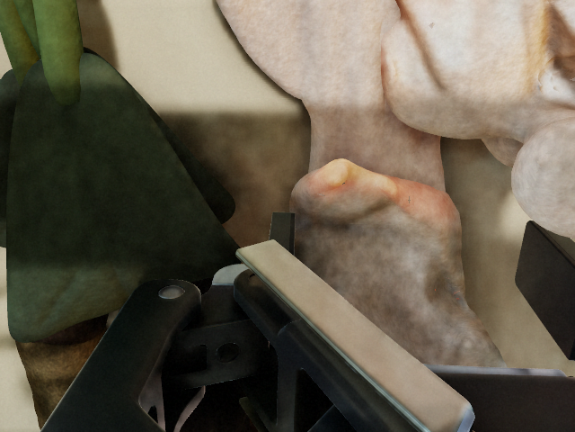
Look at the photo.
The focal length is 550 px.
<question>camera to the point at column 130, row 255 longer than camera to the point at column 83, row 404? Write 1 for yes and 0 for no.</question>
<answer>1</answer>
<question>What's the distance to the point at column 536, row 232 from the camera position? I need it in m.</question>
<answer>0.152 m</answer>
<question>What depth would a depth sensor at the camera report for the point at column 11, row 181? I need it in m.</question>
<answer>0.130 m</answer>
<question>How far away does the point at column 506, row 14 sit from the point where this was shot? I need it in m.</question>
<answer>0.132 m</answer>
<question>how far away is the point at column 83, row 404 from the point at column 130, row 255
I need it in m.</question>
<answer>0.057 m</answer>
<question>how far apart the point at column 305, row 340 and the point at column 11, row 181
I need it in m.</question>
<answer>0.084 m</answer>
<question>If you stretched a string from the point at column 167, row 283 straight to the point at column 506, row 14, how long would it be? I need it in m.</question>
<answer>0.101 m</answer>
<question>Give me the range from the camera to the point at column 305, row 340. I need it in m.</question>
<answer>0.092 m</answer>
